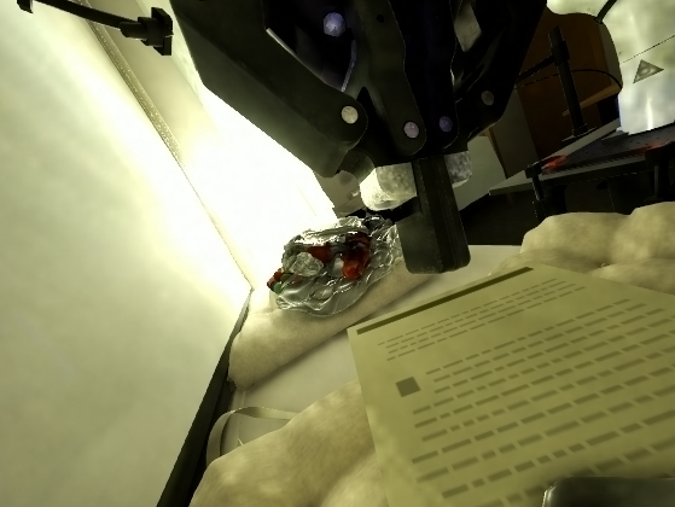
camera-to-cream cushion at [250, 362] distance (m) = 0.341
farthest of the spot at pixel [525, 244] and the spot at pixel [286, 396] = spot at pixel [286, 396]
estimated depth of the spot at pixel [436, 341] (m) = 0.121
